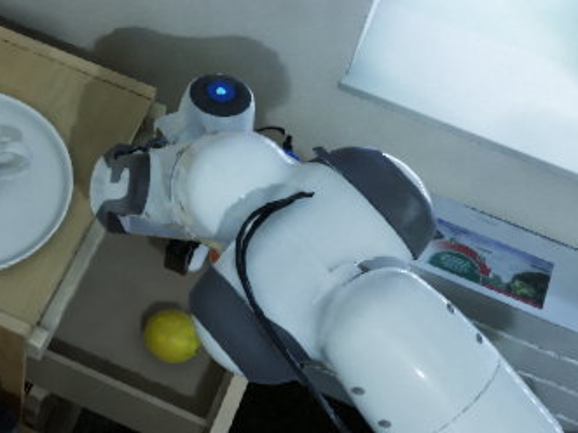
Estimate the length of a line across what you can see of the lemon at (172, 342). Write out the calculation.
True size ≈ 6.9 cm
Opposite edges: (160, 310), (180, 363)
Size in pixels = √((180 − 160)² + (363 − 310)²) = 57 px
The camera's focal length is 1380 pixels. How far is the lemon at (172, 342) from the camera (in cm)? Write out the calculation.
Distance from the camera = focal length × true size ÷ size in pixels = 1380 × 6.9 ÷ 57 = 167.1 cm
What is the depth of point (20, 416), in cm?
175.8
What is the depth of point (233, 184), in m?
1.14
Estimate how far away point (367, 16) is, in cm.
168.0
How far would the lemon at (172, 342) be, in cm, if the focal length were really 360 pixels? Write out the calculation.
Distance from the camera = focal length × true size ÷ size in pixels = 360 × 6.9 ÷ 57 = 43.6 cm
